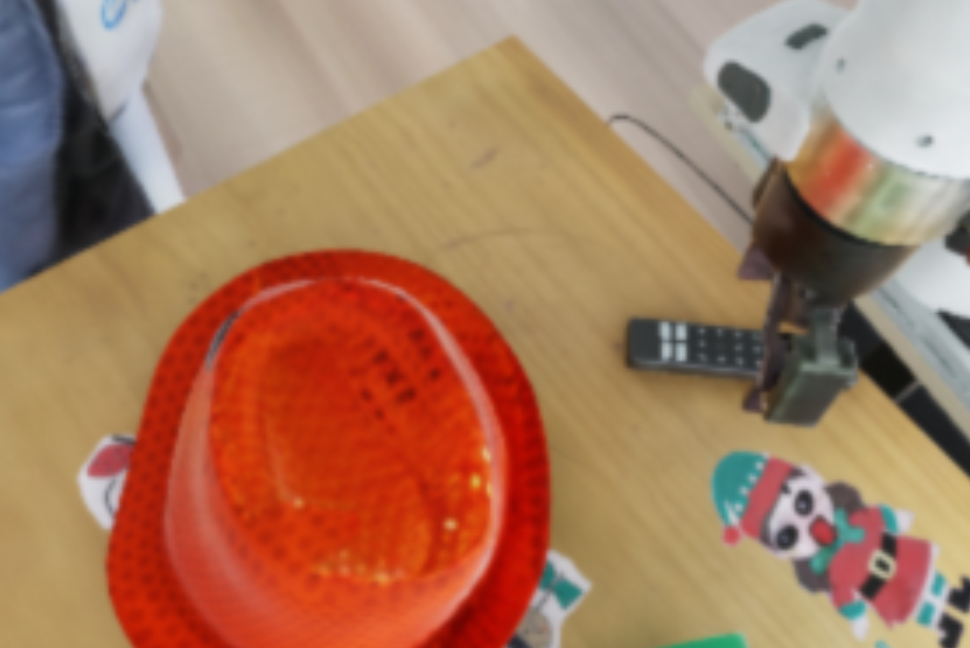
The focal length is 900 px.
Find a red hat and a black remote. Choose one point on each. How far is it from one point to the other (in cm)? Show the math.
Red hat: pixel (358, 590), depth ≈ 35.0 cm
Black remote: pixel (688, 348), depth ≈ 56.6 cm
Offset across the image ≈ 18.8 cm
Depth offset = 56.6 − 35.0 = 21.6 cm
Total distance = √(offset across the image² + depth offset²) = √(18.8² + 21.6²) = 28.6 cm
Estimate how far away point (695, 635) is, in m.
0.493
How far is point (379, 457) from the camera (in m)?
0.384
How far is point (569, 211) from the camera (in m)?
0.628
